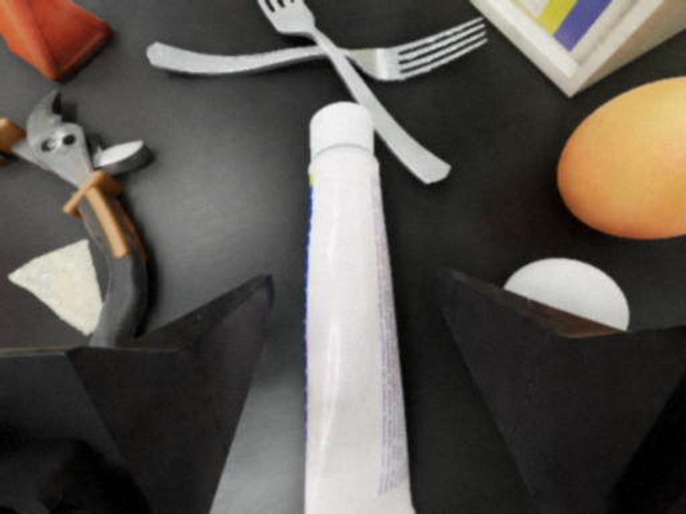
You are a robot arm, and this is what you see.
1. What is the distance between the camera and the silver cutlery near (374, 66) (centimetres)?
16.7
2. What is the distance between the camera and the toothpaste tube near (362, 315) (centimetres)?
9.9
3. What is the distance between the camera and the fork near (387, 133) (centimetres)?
15.4
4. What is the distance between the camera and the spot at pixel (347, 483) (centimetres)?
9.0
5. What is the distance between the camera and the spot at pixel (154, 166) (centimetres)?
15.2
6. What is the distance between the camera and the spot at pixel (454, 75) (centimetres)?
16.9
